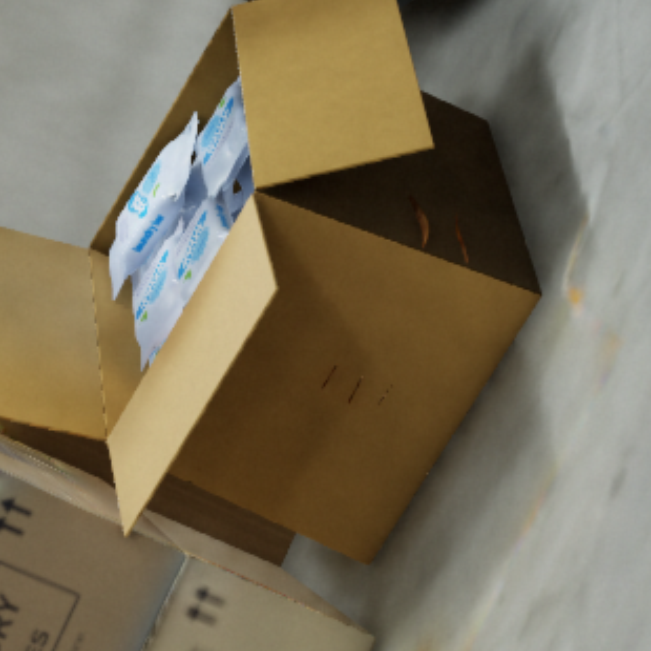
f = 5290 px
[request] The open brown cardboard box at pixel column 269, row 339 — depth?
1: 13.7 ft 2: 29.3 ft 3: 6.4 ft
[reply] 1
[request] Quick one: depth of the brown carton at pixel column 38, row 597?
1: 13.5 ft 2: 43.7 ft 3: 24.3 ft
[reply] 1
[request] how far away is the spot at pixel column 200, row 439 from the camera in this shot
1: 29.3 ft 2: 13.9 ft
[reply] 2
[request] Estimate the camera's range to the spot at pixel column 414, row 351.
1: 13.8 ft 2: 9.0 ft 3: 21.1 ft
[reply] 1
[request] How much distance separates the camera from the spot at pixel column 295, row 616?
1: 13.7 ft 2: 6.4 ft
[reply] 1
[request] Judge whether the spot at pixel column 414, row 160 lies more than 6 ft away from the camera.
1: No 2: Yes
[reply] 2
